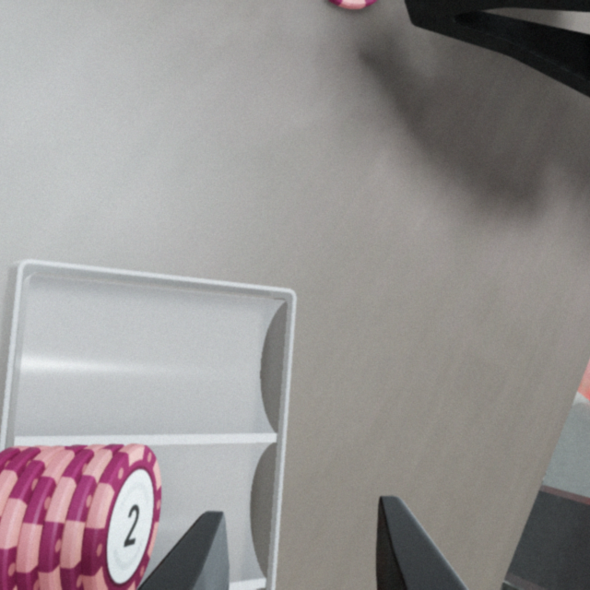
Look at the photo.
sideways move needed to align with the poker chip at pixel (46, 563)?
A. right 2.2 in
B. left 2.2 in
B
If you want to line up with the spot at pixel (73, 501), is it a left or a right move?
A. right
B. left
B
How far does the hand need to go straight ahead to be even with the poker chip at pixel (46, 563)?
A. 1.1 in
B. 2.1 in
A
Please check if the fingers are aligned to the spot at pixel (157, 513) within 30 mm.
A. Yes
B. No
B
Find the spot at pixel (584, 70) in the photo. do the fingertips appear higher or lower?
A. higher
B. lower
B
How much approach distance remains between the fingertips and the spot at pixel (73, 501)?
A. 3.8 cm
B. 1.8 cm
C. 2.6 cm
A
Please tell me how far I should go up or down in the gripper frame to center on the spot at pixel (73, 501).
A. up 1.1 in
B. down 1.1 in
B
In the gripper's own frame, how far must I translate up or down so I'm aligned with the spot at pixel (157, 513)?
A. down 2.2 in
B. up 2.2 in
A
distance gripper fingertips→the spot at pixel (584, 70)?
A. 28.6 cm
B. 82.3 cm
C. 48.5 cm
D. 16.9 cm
D
